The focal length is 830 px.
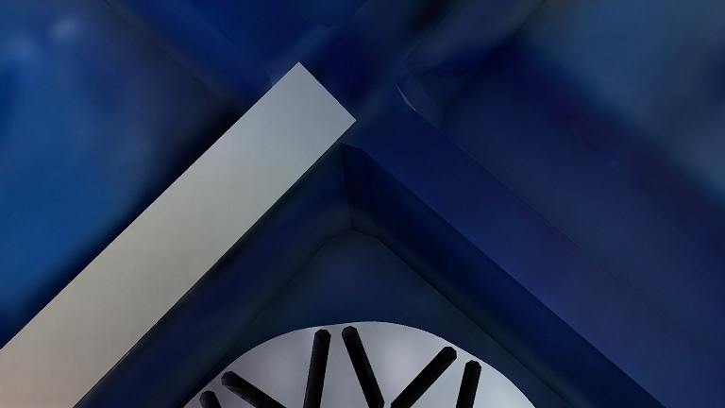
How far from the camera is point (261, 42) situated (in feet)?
0.54

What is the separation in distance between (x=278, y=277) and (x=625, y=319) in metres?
0.07

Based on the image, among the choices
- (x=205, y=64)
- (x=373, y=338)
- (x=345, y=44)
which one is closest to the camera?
(x=373, y=338)

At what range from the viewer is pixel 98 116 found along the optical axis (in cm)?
19.4

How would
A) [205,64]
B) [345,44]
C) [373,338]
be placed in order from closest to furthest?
1. [373,338]
2. [345,44]
3. [205,64]

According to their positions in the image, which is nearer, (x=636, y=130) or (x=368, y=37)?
(x=368, y=37)

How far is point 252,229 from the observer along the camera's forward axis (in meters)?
0.16

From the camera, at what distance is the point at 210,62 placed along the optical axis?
0.596 feet

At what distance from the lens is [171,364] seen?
0.17m

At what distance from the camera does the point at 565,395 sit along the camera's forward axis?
17.7 centimetres

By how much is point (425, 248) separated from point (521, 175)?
0.03m

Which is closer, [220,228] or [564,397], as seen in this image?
[220,228]

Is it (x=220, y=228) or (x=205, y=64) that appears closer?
(x=220, y=228)

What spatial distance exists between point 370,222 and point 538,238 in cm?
4.1

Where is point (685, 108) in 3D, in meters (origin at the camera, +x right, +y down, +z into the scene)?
(0.076, -0.023, 0.195)

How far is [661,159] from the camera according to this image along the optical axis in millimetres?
193

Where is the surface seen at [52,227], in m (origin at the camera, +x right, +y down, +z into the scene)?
(-0.070, 0.005, 0.188)

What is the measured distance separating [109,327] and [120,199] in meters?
0.05

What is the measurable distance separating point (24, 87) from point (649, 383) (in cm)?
15.1

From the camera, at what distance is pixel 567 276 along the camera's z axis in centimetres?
15.4

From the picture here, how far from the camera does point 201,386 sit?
0.591 feet

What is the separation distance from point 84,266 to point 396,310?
0.230 ft

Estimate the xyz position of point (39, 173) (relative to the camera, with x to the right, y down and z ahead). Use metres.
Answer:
(-0.074, -0.007, 0.191)
